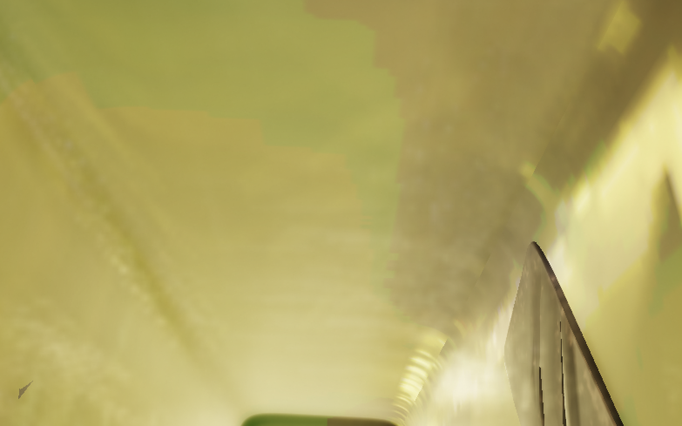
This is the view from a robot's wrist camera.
Input: Which is nearer in depth, pixel column 427, row 331 or pixel column 382, row 404?
Output: Pixel column 427, row 331
Input: Guess how far pixel column 352, row 226 is from the lens. [m]
Output: 0.083 m
Input: Camera-to-pixel column 118, row 248 range, in m?
Output: 0.082 m
Input: Where along the depth axis is pixel column 422, row 371, counting from the camera, in m?
Output: 0.137 m
Input: Pixel column 278, row 262 vs pixel column 212, row 126, which is nearer the lens?
Output: Pixel column 212, row 126
